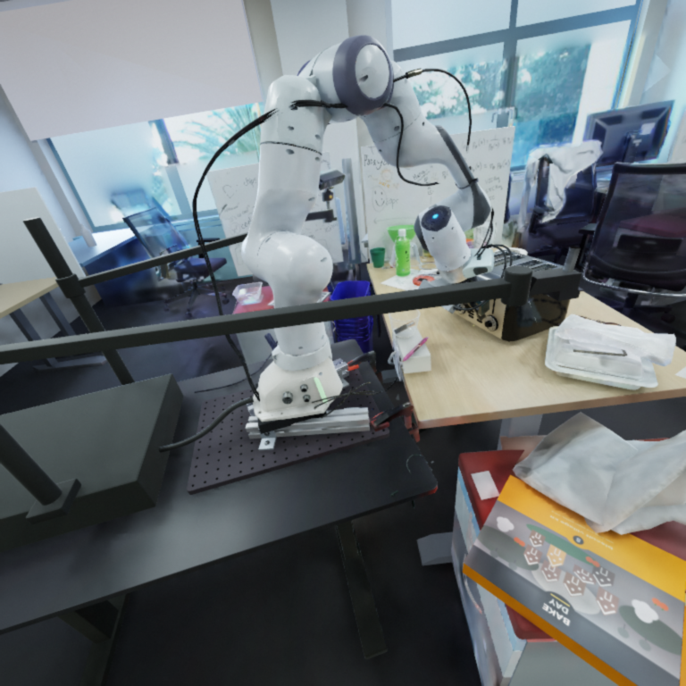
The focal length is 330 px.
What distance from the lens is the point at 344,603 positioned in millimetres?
1131

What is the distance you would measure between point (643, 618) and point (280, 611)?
1.024 m

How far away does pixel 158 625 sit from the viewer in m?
1.144

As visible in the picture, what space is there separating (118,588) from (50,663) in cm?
99.6

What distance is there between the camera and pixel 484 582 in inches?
24.87

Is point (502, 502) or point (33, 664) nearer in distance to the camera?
point (502, 502)

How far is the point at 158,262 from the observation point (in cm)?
91.8

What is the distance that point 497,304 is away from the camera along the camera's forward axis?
3.228 feet

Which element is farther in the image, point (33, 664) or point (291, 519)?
point (33, 664)

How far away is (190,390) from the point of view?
40.57 inches

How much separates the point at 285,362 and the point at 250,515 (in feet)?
1.020

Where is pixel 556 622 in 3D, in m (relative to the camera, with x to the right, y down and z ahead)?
(0.357, 0.466, 0.558)

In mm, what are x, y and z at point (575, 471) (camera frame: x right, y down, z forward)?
(517, 285, 743)

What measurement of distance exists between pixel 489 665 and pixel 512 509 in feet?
1.449

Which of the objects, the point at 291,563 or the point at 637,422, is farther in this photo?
the point at 637,422

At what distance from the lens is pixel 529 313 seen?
95.7 cm

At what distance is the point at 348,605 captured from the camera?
112.5cm
